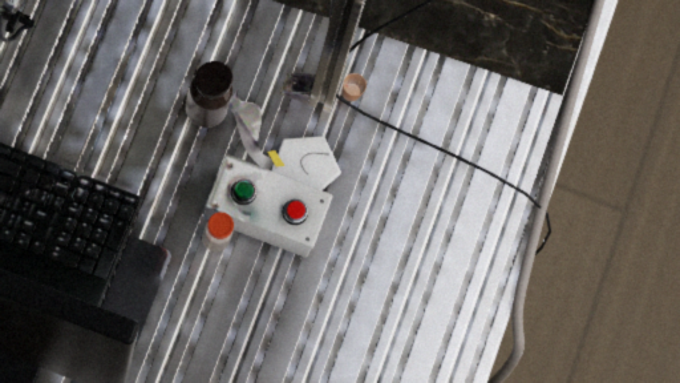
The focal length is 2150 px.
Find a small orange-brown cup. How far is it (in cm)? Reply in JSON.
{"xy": [353, 81], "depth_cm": 264.2}
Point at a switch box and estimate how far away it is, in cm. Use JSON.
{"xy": [271, 205], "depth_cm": 253.2}
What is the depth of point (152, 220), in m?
2.574
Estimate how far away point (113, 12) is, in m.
2.631
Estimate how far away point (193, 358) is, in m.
2.538
